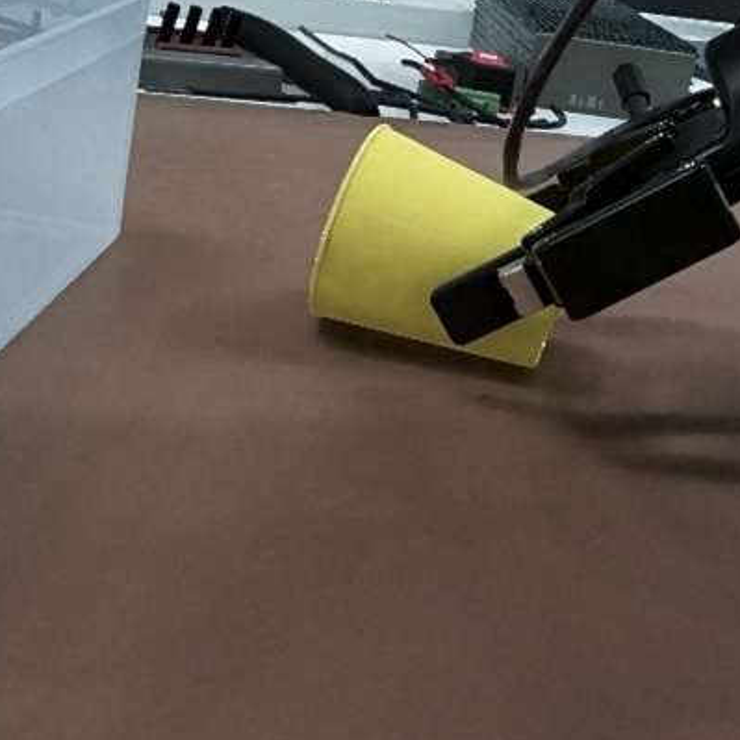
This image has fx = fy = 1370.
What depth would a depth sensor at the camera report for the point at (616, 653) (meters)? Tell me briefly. Estimated at 0.346 metres.
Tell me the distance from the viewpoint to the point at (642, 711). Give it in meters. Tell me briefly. About 0.325 metres.
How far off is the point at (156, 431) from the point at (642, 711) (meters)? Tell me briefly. Best guess: 0.172 metres.
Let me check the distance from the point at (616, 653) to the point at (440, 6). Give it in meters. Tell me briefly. Close to 0.946 metres.
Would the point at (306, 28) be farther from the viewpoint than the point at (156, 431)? yes
